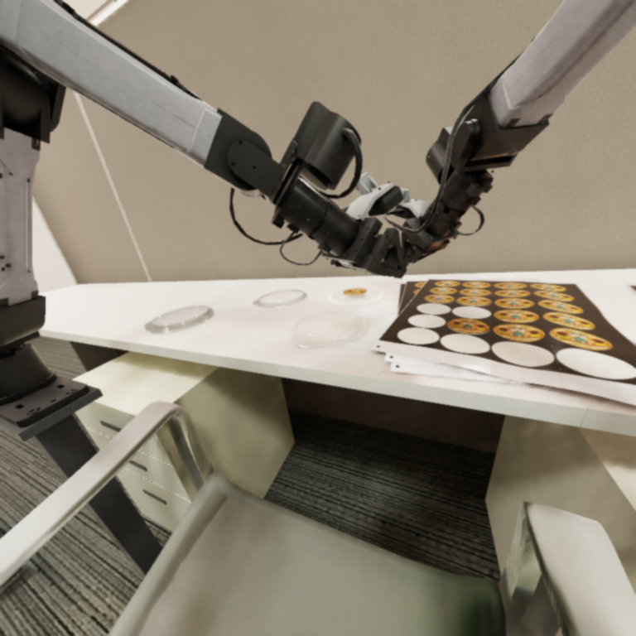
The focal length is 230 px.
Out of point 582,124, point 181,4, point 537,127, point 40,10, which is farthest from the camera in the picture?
point 181,4

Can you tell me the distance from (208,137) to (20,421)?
1.267 feet

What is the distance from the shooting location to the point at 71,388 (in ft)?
1.061

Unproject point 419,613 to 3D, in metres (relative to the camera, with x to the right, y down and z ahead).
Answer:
(0.134, 0.391, 0.310)

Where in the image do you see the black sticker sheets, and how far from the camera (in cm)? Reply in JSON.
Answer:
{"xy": [395, 358], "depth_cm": 34.0}

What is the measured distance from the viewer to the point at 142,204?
3.666 ft

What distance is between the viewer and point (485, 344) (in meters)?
0.342

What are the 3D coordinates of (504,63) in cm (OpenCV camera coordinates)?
(42.6, -58.1, 53.5)

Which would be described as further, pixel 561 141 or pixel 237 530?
pixel 561 141

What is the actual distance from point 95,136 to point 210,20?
765mm

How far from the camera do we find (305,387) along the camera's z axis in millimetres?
1190

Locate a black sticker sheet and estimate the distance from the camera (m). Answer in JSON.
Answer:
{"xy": [456, 374], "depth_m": 0.296}

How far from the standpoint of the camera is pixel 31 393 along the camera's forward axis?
324 millimetres

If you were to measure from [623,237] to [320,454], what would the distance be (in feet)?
3.844

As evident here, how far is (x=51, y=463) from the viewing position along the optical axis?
373mm

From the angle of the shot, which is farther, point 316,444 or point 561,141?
point 316,444

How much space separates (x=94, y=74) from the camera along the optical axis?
0.220 metres

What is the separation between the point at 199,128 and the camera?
9.43 inches

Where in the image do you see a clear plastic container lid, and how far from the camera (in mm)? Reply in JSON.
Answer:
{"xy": [327, 324], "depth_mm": 469}

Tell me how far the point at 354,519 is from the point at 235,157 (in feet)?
3.363
